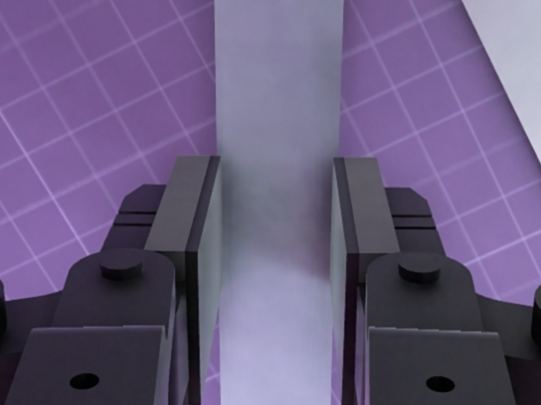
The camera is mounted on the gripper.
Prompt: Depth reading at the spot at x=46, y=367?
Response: 0.088 metres

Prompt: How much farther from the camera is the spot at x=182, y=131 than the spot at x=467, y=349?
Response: 0.105 metres

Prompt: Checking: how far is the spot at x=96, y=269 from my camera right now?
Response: 0.116 metres

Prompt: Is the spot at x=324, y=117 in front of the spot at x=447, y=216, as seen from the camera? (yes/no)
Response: Yes

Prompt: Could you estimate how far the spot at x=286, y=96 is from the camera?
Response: 0.150 metres

